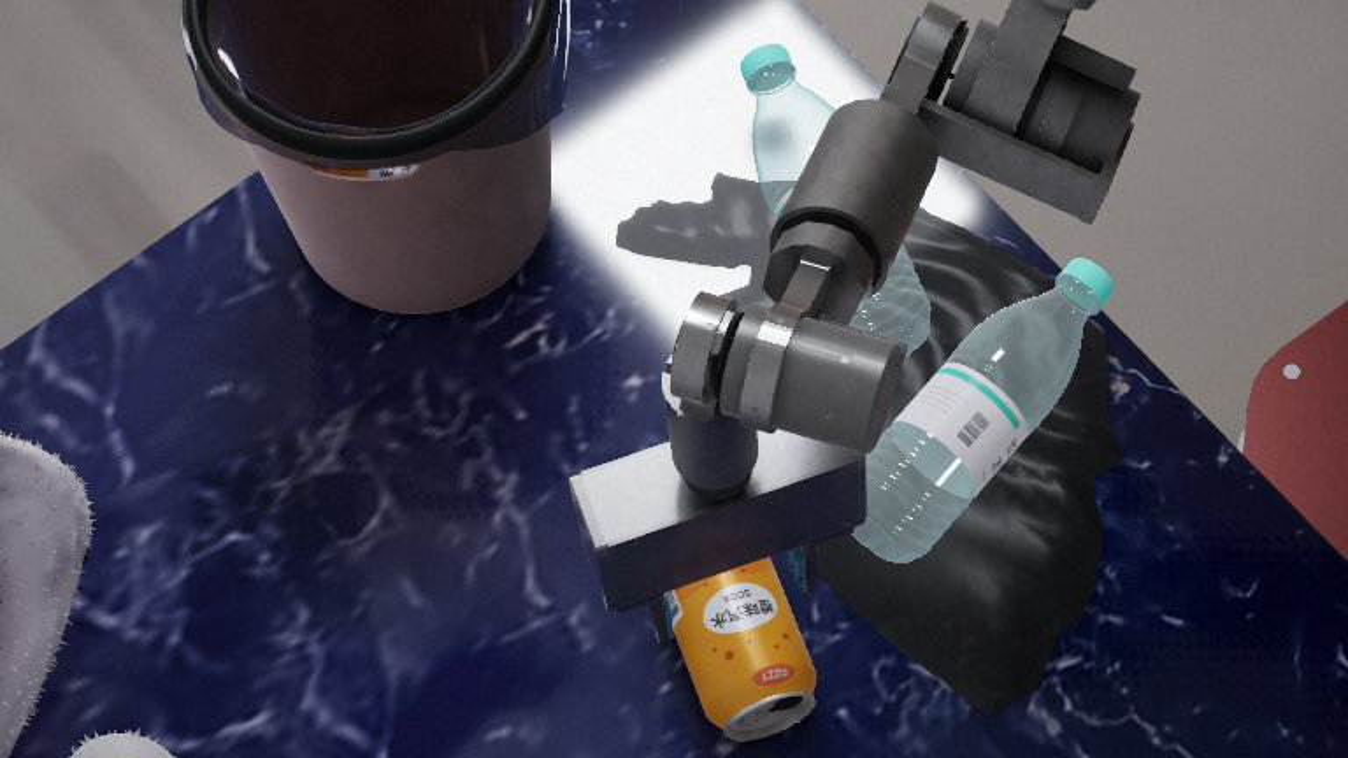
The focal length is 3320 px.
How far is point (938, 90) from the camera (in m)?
1.69
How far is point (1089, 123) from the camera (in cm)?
167.8
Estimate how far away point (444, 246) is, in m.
1.91
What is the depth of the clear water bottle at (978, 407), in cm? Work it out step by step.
True span ~ 19.9 cm
Opposite edges: (862, 543), (1084, 285)
Span in the image = sqrt((1084 - 862)**2 + (543 - 285)**2) = 340 px
Depth = focal length * true span / span in the image = 3320 * 19.9 / 340 = 194.3 cm
